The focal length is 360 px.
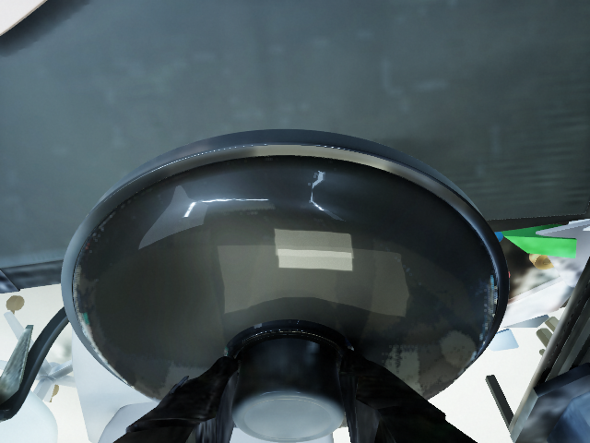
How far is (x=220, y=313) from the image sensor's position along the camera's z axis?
0.084m

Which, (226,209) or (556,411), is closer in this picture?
(226,209)

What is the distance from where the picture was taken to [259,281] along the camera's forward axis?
7.7cm

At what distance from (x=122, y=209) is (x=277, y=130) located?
3.6 centimetres

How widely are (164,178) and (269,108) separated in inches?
4.33

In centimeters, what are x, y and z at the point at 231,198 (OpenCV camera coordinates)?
(-1.2, -0.4, 6.8)

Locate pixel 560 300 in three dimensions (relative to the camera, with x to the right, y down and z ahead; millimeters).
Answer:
(400, 119, 537)

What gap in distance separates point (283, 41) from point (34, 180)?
0.497 feet

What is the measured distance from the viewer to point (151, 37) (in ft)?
0.496

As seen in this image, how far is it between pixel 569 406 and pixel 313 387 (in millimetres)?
326

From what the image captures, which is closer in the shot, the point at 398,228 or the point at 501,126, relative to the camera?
the point at 398,228

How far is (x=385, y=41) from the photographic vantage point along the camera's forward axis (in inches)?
6.03

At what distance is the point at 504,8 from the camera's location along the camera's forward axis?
0.480 feet

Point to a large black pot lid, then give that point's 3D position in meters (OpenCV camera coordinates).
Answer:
(312, 225), at (0.004, 0.001, 0.070)

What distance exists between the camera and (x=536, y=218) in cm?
21.2

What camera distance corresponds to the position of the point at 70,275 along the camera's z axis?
0.286 feet

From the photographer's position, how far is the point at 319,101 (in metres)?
0.168

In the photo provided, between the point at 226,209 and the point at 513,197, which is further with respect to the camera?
the point at 513,197
